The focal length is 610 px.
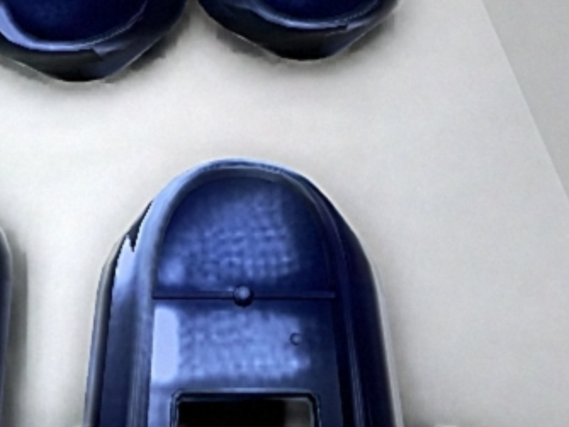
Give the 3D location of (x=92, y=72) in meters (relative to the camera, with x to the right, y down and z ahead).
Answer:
(-0.051, -0.038, 0.156)

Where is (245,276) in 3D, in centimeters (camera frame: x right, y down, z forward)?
(-0.8, 1.3, 12.2)

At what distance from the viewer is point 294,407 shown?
12.9 cm

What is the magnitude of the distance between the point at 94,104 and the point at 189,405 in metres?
0.082

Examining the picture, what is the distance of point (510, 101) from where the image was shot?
172 millimetres

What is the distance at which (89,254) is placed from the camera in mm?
138

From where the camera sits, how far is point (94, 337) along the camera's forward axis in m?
0.120

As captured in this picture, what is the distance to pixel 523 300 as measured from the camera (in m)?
0.146

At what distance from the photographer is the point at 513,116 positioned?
0.557 feet

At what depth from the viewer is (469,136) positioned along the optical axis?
6.50 inches

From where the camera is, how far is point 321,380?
11.5 centimetres

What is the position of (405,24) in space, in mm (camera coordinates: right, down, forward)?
(35, -56, 181)

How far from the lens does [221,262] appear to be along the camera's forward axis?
0.123m

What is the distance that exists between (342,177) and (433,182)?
23mm
